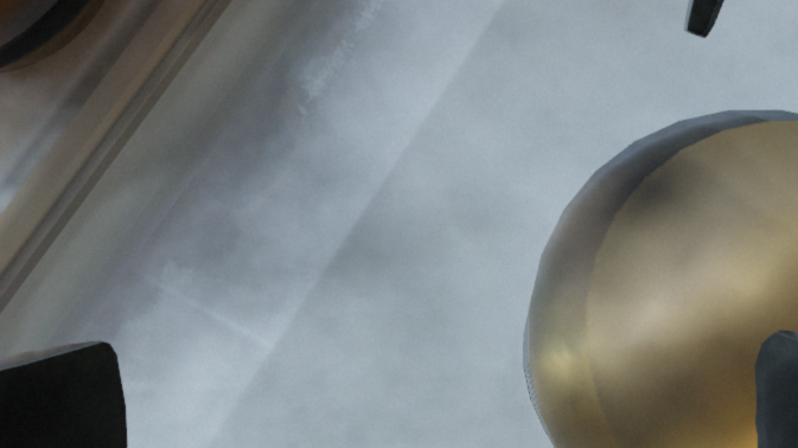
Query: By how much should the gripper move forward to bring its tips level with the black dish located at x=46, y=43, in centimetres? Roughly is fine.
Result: That'd be 24 cm.
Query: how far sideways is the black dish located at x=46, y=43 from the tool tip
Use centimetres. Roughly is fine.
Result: About 16 cm left.
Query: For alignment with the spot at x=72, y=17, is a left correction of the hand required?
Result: Yes
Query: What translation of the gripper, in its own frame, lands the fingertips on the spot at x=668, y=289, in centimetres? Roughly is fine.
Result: Shift 5 cm right, 3 cm down and 9 cm forward.
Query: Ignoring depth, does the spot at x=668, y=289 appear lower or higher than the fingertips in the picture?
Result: In the picture, the spot at x=668, y=289 appears higher than the fingertips.
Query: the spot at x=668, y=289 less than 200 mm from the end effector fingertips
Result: Yes
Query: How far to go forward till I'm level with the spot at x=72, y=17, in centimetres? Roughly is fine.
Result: Looks like 24 cm.
